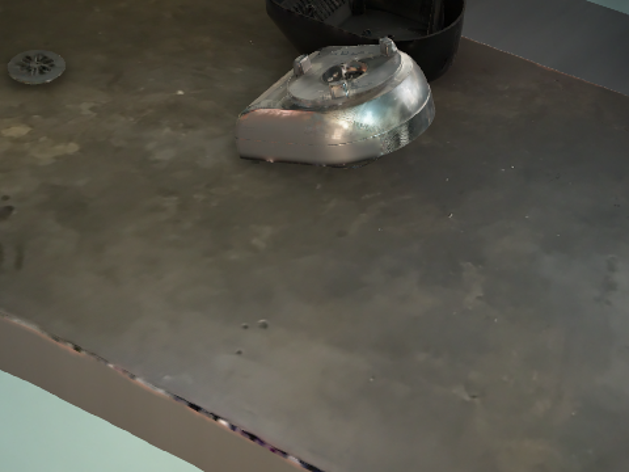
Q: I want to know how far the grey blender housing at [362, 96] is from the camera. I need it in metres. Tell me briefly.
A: The grey blender housing at [362, 96] has a depth from the camera of 1.75m.
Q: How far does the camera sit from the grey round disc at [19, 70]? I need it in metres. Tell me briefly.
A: The camera is separated from the grey round disc at [19, 70] by 1.94m.
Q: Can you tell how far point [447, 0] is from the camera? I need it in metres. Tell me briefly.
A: Relative to the camera, point [447, 0] sits at a depth of 1.99m.
